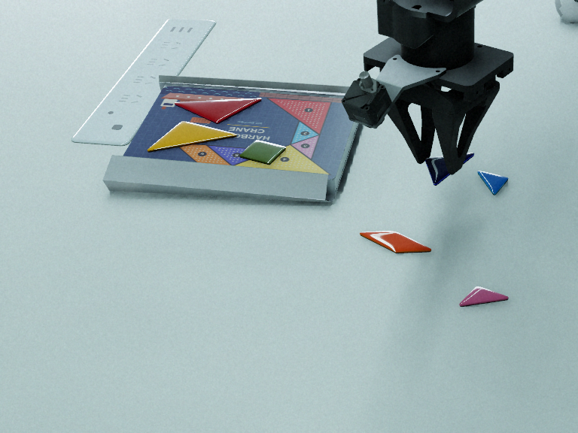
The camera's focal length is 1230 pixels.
Q1. I'd like to know the distance between the white power strip at (90,128) and pixel (54,124). Give it in mm.
A1. about 43 millimetres

Q2. I'd like to know the distance between the tangram puzzle at (209,169) and pixel (190,327). Give it in mm.
A2. about 190 millimetres

Q3. I'd like to know the distance between pixel (532,201) and pixel (437,33). Give it in mm.
A3. about 200 millimetres

Q4. I'd like to know the distance between pixel (533,306) and pixel (371,9). Give it in mm.
A4. about 572 millimetres

Q5. What's the distance from my viewpoint to the tangram puzzle at (209,169) (mm)?
A5. about 1070 millimetres

Q6. Work out which of pixel (437,33) and the white power strip at (90,128) is closer to the camera.
A6. pixel (437,33)

